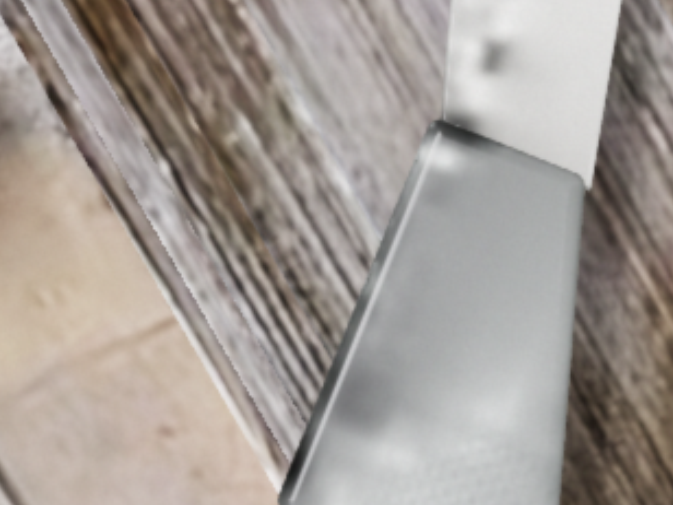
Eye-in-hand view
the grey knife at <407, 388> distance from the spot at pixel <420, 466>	0.006 m.
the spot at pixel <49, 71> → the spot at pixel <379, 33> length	0.054 m.
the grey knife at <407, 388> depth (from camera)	0.126 m.
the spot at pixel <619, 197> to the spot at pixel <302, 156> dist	0.034 m.
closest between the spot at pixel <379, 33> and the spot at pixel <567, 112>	The spot at pixel <567, 112>.
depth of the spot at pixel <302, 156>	0.177 m.
